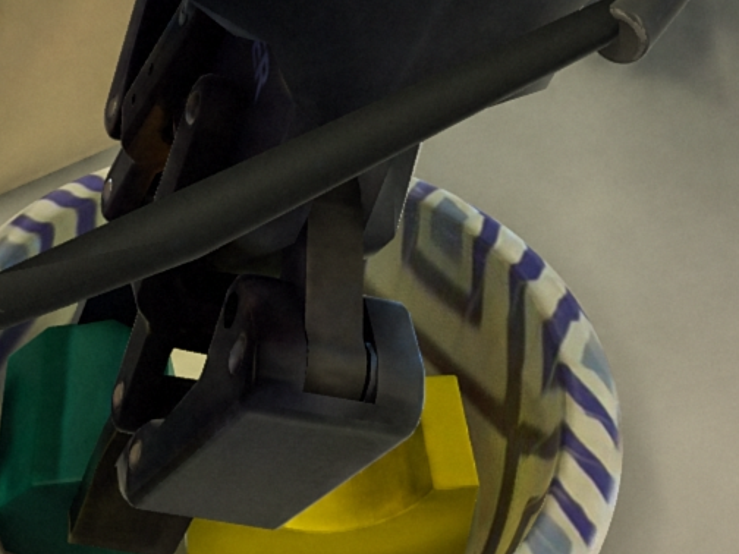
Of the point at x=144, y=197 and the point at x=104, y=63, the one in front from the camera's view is the point at x=144, y=197.
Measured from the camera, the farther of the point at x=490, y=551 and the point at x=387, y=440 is the point at x=490, y=551.
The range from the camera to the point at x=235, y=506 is 271mm.
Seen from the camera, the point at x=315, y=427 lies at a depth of 237mm.
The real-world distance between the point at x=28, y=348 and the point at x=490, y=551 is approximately 106mm.
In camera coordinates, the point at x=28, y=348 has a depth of 346mm.
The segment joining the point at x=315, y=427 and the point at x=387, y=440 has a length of 12mm.
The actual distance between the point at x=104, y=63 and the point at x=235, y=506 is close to 183mm.
